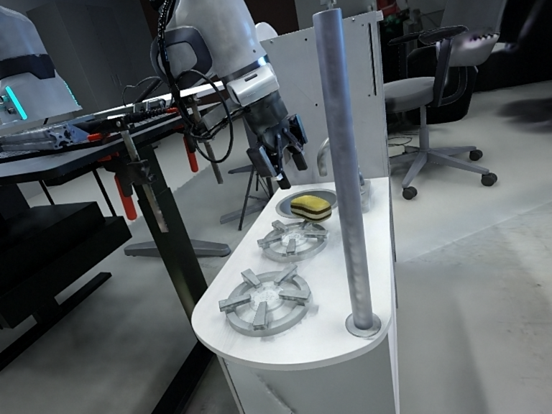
> Camera-to-grey office chair at (x=480, y=29) range, in cm? No need to be exact. Don't use digits.
One hundred fifty-eight centimetres
> For the log: distance between pixel (x=132, y=255) and pixel (x=340, y=19), in cm? No need to be exact. Don't use digits.
One hundred seventy-four centimetres
> I'd like the distance from the camera to the yellow sponge cake slice at (x=319, y=212). Report lengths in cm. No need to be exact. Don't use digits.
Sixty-two centimetres
> How far is the tap spout at (x=323, y=167) from me, looking through this camera, in cm? No need to be exact. Don't use digits.
Sixty-eight centimetres
> What depth would a depth sensor at the camera report for pixel (x=340, y=19), in cm? No need to be exact. Don't use digits.
Twenty-eight centimetres
> How much farther off is pixel (x=77, y=251) than pixel (x=341, y=310), in cm? No need to be exact. Don't use digits.
Sixty-six centimetres
> What distance separates the yellow sponge cake slice at (x=319, y=212) from the tap spout at (x=323, y=167), in cm? No need to be exact. Don't use digits.
Twelve centimetres
> What's the distance from my viewpoint to pixel (x=118, y=221), in cm? No need to be exact. Don't use digits.
One hundred twenty-seven centimetres
